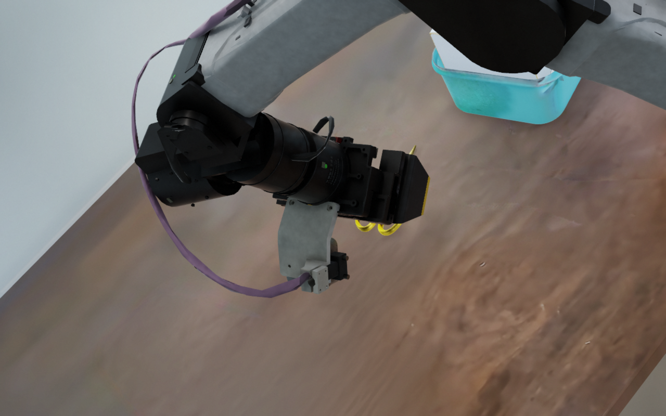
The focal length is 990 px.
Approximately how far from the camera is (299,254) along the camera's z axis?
33.01 inches

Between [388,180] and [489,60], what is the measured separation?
25.6 centimetres

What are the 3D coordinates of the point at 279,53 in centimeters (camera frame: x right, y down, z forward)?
(-3.5, -10.1, 64.3)

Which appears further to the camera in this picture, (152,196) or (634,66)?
(152,196)

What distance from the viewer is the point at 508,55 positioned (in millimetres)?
570

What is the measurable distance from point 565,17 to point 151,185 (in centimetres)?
38.6

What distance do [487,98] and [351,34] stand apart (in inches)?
13.15

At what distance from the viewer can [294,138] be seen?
0.765m

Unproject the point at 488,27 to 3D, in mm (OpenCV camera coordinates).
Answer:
(88, -102, 556)

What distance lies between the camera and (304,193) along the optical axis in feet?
2.618

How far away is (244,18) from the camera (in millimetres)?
652

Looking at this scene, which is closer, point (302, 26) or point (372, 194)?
point (302, 26)

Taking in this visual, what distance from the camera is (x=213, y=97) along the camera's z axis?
681 millimetres

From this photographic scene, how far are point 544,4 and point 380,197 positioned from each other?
31.2 cm

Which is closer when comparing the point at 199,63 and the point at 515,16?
the point at 515,16

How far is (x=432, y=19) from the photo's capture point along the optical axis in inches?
22.04

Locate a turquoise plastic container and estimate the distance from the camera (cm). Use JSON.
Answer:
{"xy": [547, 95], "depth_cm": 88.1}

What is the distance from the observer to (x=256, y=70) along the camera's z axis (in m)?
0.659
